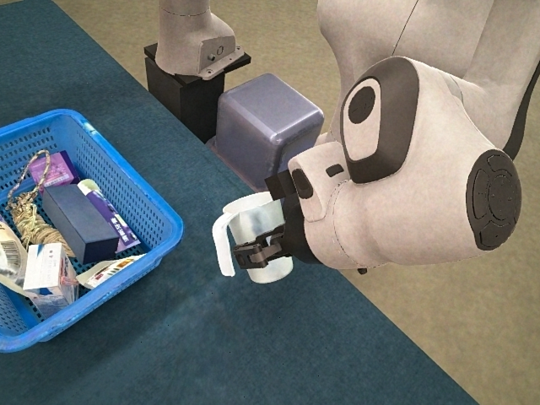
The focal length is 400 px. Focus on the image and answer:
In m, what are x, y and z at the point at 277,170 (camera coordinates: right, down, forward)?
(0.017, -0.075, 0.925)

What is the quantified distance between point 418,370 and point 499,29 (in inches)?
19.03

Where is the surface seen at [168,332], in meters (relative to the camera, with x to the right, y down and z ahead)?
(-0.150, 0.191, 0.589)

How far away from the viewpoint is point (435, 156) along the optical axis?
0.288 meters

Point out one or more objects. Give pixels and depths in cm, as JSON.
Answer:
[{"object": "dark blue box", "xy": [73, 224], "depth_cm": 58.6}, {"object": "purple package", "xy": [61, 166], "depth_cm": 68.2}, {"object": "small white box", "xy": [49, 298], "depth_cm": 51.6}]

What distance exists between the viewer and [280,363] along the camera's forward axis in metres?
0.586

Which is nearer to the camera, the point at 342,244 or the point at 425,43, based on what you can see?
the point at 342,244

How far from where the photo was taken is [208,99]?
103.7 cm

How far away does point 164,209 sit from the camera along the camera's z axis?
59.2cm

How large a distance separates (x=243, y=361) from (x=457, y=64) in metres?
0.494

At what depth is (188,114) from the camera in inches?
40.01

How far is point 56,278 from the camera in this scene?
501 millimetres

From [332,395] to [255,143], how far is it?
536mm

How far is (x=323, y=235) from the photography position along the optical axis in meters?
0.377

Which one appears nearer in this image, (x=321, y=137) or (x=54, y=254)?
(x=54, y=254)

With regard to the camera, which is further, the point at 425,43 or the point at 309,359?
the point at 309,359

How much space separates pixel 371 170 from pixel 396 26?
10.84 inches

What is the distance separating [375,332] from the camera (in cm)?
63.7
